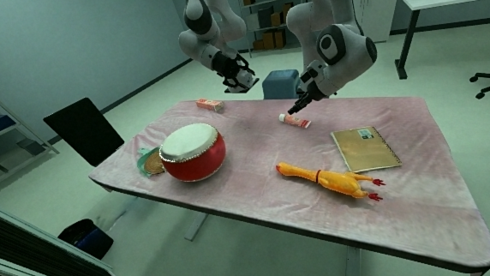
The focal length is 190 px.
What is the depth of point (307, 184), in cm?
59.9
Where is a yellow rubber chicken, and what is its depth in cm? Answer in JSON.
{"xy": [342, 180], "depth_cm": 51.9}
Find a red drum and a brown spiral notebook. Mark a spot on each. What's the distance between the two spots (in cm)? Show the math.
Red drum: at (201, 142), depth ≈ 65.3 cm
Brown spiral notebook: at (352, 149), depth ≈ 66.2 cm
Gap across the image ≈ 51.8 cm
Depth gap = 66.2 - 65.3 = 0.9 cm
Distance = √(gap across the image² + depth gap²) = √(51.8² + 0.9²) = 51.8 cm
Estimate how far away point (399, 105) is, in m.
0.804
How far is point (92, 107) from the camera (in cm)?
141.5
